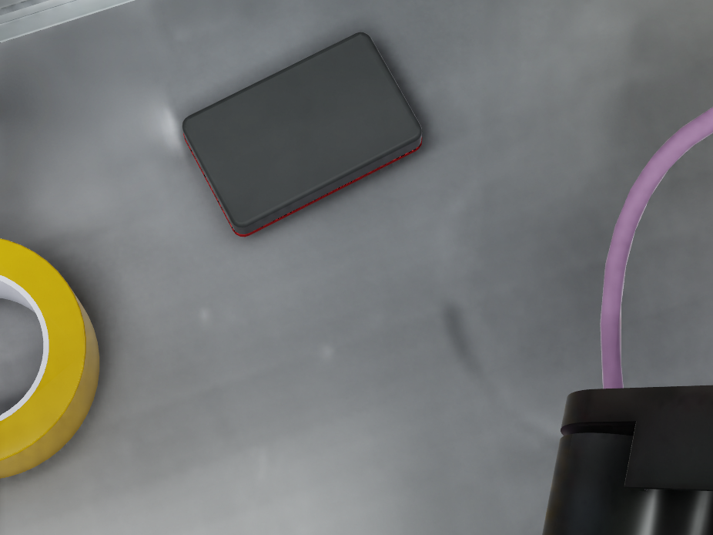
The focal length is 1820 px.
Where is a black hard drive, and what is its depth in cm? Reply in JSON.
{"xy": [307, 119], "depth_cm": 92.3}
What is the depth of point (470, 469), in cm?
90.0
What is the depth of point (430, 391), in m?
0.91
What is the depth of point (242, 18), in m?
0.96
